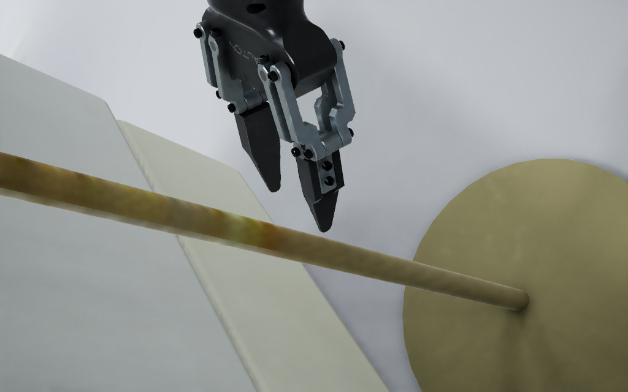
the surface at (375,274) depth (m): 0.516
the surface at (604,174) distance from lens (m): 0.666
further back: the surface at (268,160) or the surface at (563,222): surface at (563,222)
